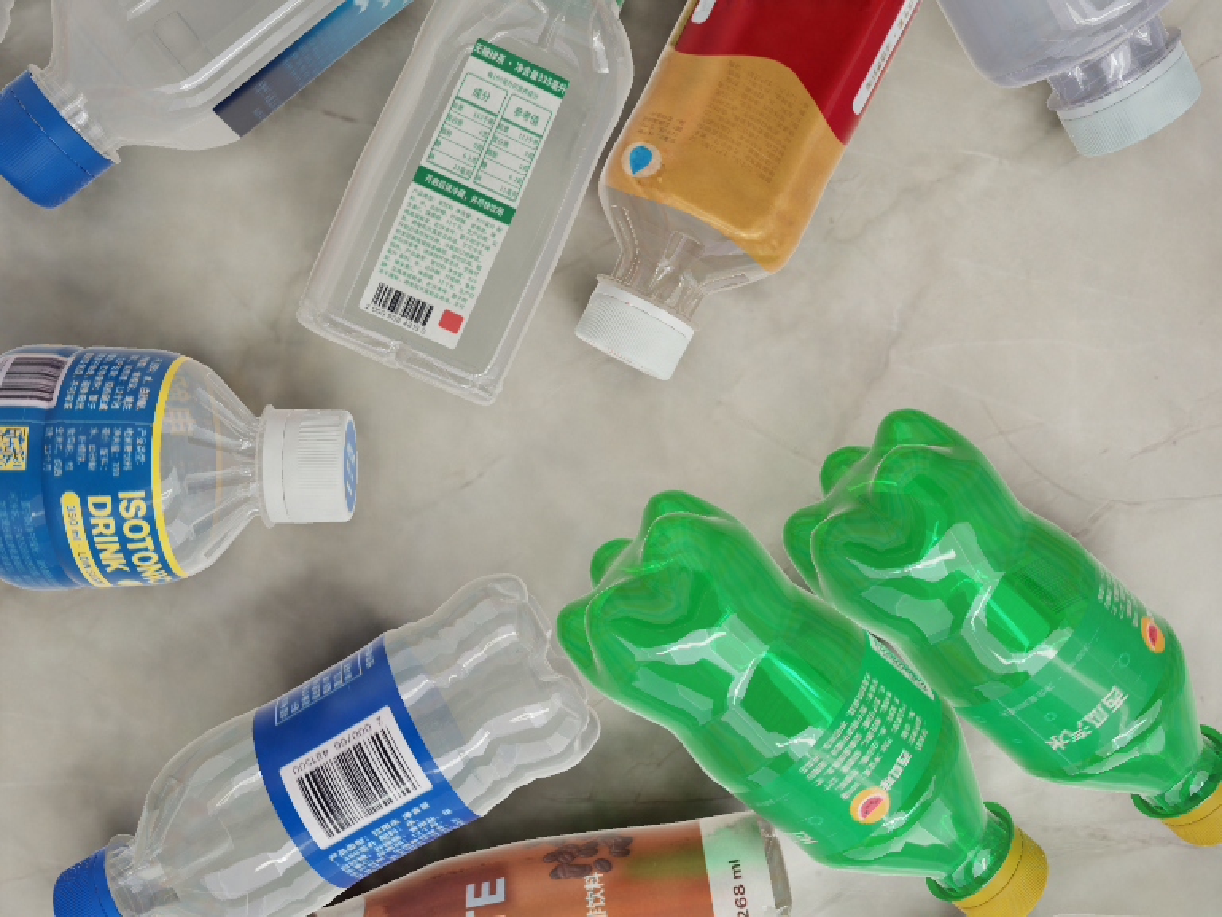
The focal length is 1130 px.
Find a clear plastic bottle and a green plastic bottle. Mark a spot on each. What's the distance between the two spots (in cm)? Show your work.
Clear plastic bottle: pixel (447, 265), depth ≈ 28.5 cm
Green plastic bottle: pixel (1033, 602), depth ≈ 30.7 cm
Difference across the image ≈ 17.9 cm
Depth difference = 30.7 − 28.5 = 2.2 cm
Distance = √(difference across the image² + depth difference²) = √(17.9² + 2.2²) = 18.0 cm
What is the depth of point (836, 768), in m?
0.30
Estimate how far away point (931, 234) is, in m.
0.36
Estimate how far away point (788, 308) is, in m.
0.35
